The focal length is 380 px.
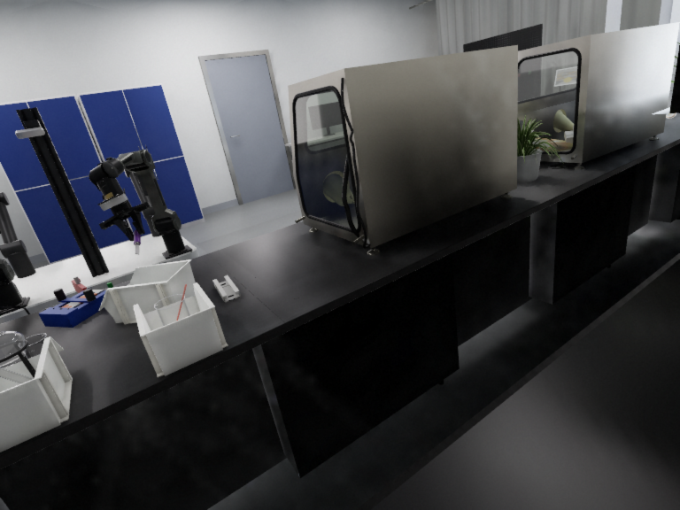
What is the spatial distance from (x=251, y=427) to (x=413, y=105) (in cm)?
115.1

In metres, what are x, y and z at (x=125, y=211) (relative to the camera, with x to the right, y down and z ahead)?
(-0.680, -0.139, 1.202)

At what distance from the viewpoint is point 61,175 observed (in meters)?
1.432

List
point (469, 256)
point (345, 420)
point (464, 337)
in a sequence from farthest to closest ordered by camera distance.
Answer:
point (464, 337) → point (469, 256) → point (345, 420)

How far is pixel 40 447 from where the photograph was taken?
690mm

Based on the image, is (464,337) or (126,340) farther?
(464,337)

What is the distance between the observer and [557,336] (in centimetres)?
183.6

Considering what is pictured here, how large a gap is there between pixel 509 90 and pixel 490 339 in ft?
3.787

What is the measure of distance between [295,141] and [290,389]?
83.6 cm

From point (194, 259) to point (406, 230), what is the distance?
81.8cm

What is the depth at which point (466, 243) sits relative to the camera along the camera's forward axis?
47.73 inches

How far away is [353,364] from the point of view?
1.276m

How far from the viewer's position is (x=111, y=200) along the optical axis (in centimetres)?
114.1

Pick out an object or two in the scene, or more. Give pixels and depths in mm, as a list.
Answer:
- white bin (173,343): 786 mm
- white channel (228,290): 1135 mm
- plant (533,158): 1635 mm

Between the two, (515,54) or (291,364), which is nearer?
(291,364)

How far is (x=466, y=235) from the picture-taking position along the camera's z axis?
1229 millimetres

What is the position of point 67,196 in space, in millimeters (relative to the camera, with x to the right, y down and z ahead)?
(-1038, -224, 1447)

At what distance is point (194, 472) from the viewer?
118.8 cm
